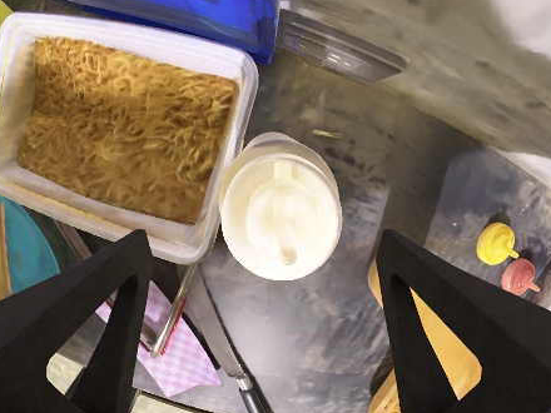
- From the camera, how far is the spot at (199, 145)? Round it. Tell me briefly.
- Approximately 30 centimetres.
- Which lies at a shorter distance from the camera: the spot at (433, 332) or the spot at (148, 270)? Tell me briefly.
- the spot at (148, 270)
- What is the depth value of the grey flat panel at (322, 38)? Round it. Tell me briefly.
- Close to 20 centimetres.
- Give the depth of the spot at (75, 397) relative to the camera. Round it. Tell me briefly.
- The depth is 7 centimetres.
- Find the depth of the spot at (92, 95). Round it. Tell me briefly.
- 28 centimetres.
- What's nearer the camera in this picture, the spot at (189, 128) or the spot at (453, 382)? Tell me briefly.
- Should be the spot at (453, 382).
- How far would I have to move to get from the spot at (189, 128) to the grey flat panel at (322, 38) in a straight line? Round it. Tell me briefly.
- I'd say 16 centimetres.
